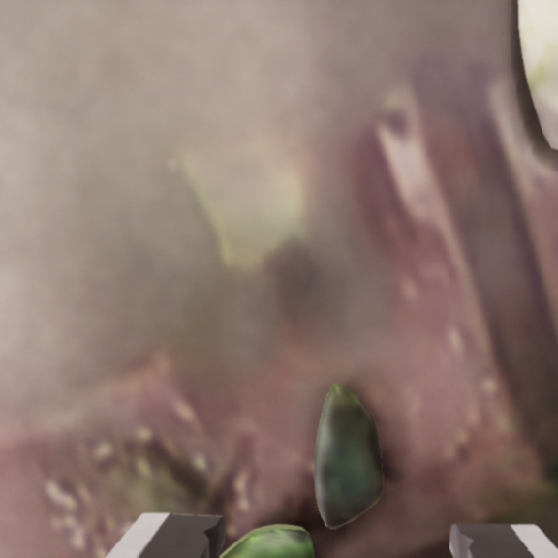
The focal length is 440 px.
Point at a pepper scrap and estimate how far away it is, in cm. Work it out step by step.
Location: (344, 456)
Edge pixels: (343, 384), (351, 521)
Size in the image = sqrt((351 - 343)^2 + (521 - 384)^2) = 137 px
Physical size ≈ 4.6 cm
Distance = focal length * physical size / size in the image = 440 * 4.6 / 137 = 14.8 cm
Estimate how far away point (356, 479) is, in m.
0.145
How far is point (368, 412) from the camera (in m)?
0.145
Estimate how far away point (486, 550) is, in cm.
7.1
